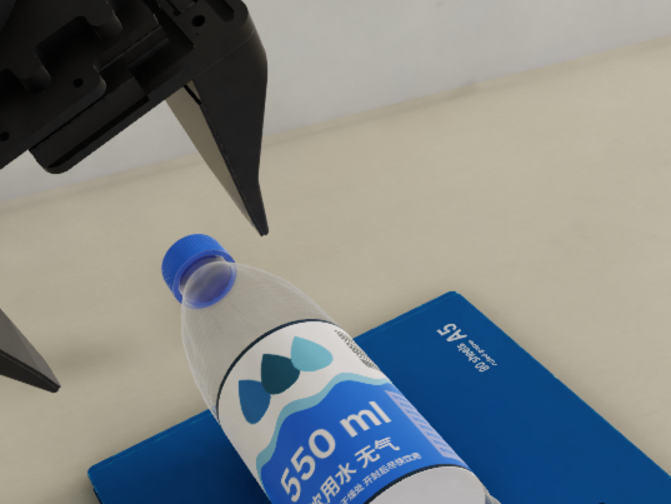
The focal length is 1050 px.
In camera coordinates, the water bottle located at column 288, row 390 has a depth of 371 mm.
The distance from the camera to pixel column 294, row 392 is 370 mm.
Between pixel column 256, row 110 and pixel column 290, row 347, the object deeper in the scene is pixel column 290, row 347.
